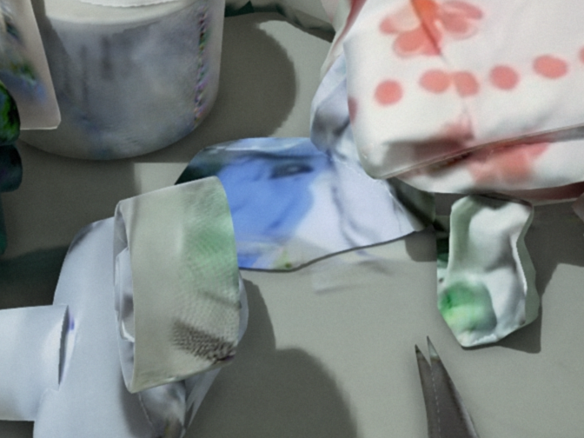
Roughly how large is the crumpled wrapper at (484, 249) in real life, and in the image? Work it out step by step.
Real span ≈ 7.3 cm
Edges: (481, 193), (491, 342)
Span in the image = √((491 − 481)² + (342 − 193)²) = 149 px
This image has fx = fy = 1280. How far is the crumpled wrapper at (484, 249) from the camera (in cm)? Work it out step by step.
Distance from the camera = focal length × real span / span in the image = 1280 × 7.3 / 149 = 62.7 cm
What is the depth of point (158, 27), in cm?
62.8
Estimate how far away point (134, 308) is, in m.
0.468
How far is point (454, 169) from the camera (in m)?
0.627
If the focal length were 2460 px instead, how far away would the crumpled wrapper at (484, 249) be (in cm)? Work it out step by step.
Distance from the camera = focal length × real span / span in the image = 2460 × 7.3 / 149 = 120.5 cm
